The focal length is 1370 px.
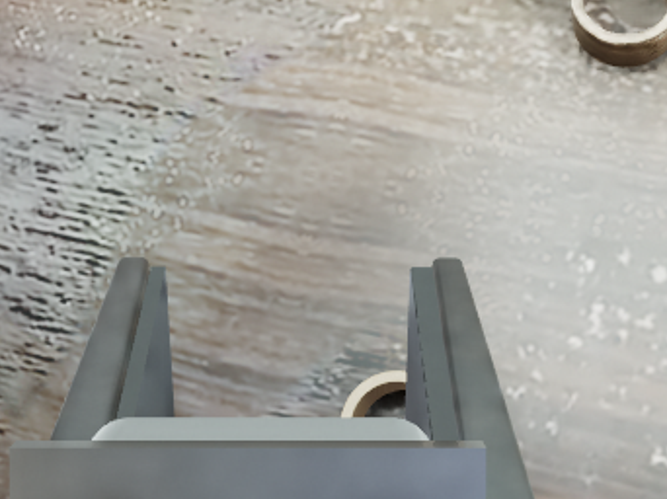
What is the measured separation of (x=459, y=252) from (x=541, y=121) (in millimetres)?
30

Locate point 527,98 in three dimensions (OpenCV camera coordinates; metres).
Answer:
(0.038, -0.029, 0.266)

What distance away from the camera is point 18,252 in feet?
0.915

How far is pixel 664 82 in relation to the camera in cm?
26.2

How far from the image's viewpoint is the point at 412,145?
268 millimetres

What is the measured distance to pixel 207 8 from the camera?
0.284 m

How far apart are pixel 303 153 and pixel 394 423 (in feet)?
0.600

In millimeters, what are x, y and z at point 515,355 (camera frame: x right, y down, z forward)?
(34, 20, 255)

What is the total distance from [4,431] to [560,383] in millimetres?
109

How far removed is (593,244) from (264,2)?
8.4 cm

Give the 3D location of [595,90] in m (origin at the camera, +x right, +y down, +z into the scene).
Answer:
(0.051, -0.031, 0.264)

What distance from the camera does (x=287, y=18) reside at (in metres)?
0.280

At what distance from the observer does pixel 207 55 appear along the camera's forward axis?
0.281 m

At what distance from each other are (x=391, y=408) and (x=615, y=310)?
0.149 ft

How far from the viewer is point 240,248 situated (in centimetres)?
27.0

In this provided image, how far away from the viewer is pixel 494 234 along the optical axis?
0.261 metres

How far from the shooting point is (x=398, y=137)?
0.883 ft

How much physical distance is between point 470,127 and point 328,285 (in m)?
0.042
